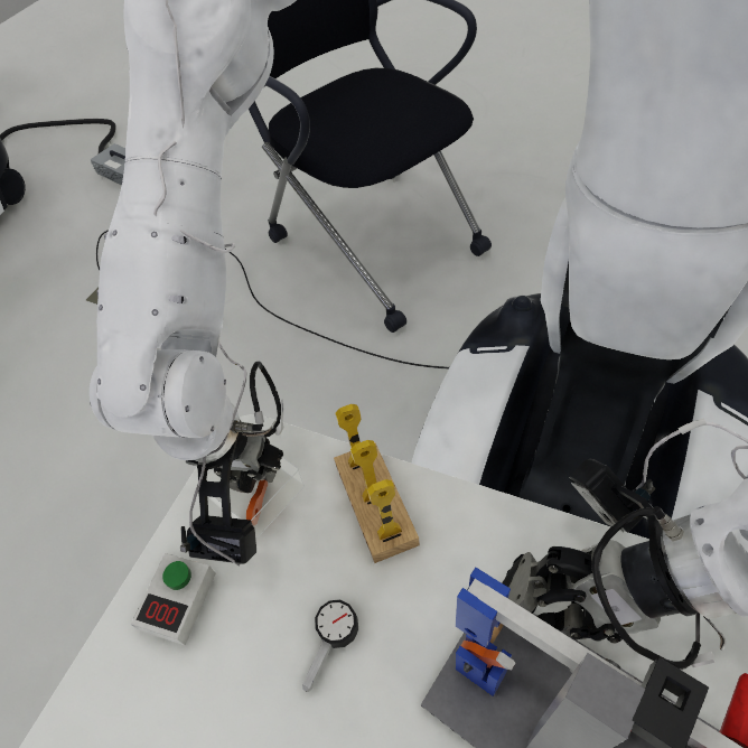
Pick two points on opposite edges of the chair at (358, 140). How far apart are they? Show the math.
Real span ≈ 56.4 cm
Edge pixels: (262, 147), (464, 133)
Apparent span = √((464 - 262)² + (147 - 133)²) = 202 px
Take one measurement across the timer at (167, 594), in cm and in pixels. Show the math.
Real span ≈ 6.5 cm
Edge pixels: (147, 586), (200, 609)
Apparent span = √((200 - 147)² + (609 - 586)²) = 58 px
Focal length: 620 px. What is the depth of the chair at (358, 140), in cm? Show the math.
Distance from the camera = focal length × real span / apparent span = 620 × 56.4 / 202 = 173.1 cm
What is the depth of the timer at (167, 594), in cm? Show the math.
Distance from the camera = focal length × real span / apparent span = 620 × 6.5 / 58 = 69.5 cm
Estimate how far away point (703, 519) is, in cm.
45.7
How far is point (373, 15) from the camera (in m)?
1.791
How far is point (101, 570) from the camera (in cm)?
148.1
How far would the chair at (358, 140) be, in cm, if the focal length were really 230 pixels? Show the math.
Distance from the camera = focal length × real span / apparent span = 230 × 56.4 / 202 = 64.2 cm
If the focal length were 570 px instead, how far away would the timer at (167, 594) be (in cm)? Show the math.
Distance from the camera = focal length × real span / apparent span = 570 × 6.5 / 58 = 63.9 cm
